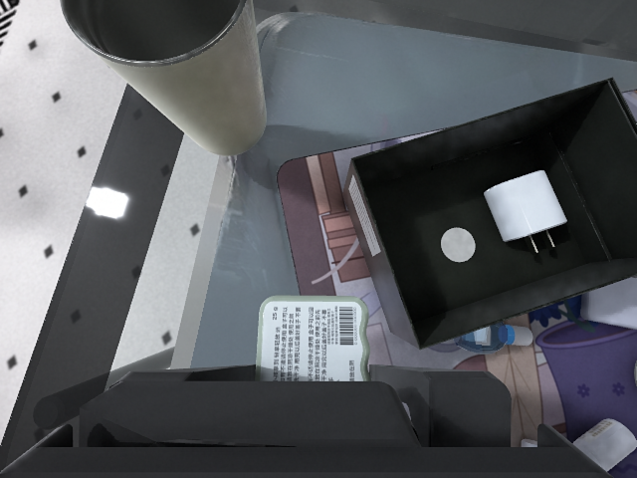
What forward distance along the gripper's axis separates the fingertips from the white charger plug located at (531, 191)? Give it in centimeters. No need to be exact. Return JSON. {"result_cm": 8}
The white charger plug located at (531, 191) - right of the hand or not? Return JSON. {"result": true}
